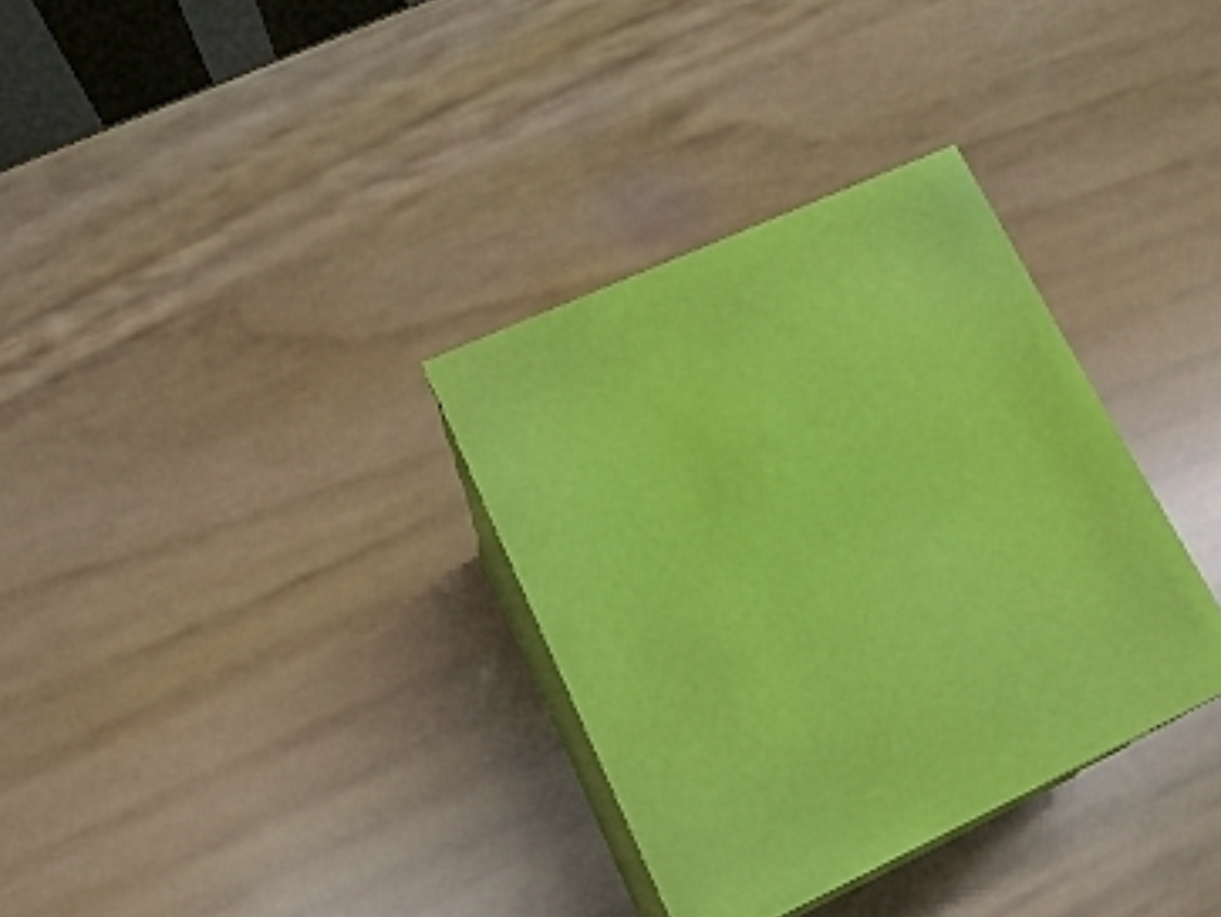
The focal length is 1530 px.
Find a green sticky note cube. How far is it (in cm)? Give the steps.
Position in the image: (942, 605)
Edge pixels: (678, 258), (965, 832)
Apparent size = sqrt((965 - 678)^2 + (832 - 258)^2) = 642 px
True size: about 5.5 cm
Depth = focal length * true size / apparent size = 1530 * 5.5 / 642 = 13.1 cm
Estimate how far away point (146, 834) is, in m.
0.170
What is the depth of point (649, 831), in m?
0.120
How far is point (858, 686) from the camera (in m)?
0.124
